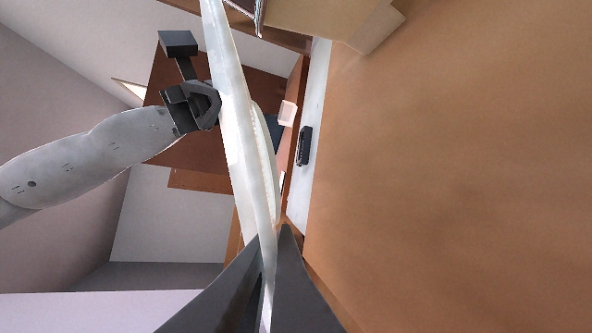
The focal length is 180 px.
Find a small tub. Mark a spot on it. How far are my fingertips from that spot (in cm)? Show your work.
Where the fingertips would meet: at (274, 239), depth ≈ 8.0 cm
Small tub: at (284, 117), depth ≈ 95.1 cm
Forward = object depth − fingertip depth = 95.1 − 8.0 = 87.1 cm
Right of the fingertips ≈ -5.1 cm
Down from the fingertips ≈ -28.4 cm
Straight-line distance = √(forward² + right² + down²) = √(87.1² + (-5.1)² + (-28.4)²) = 91.8 cm
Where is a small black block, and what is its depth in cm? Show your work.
Position in the image: (303, 144)
Opposite edges: (301, 166), (306, 125)
Span in the image = √((306 − 301)² + (166 − 125)²) = 41 px
True span ≈ 11.1 cm
Distance from the camera = focal length × true span / span in the image = 180 × 11.1 / 41 = 48.7 cm
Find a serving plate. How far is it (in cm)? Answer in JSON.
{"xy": [248, 190], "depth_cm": 23.3}
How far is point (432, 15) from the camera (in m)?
0.167
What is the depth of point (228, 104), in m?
0.208
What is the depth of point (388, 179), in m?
0.183
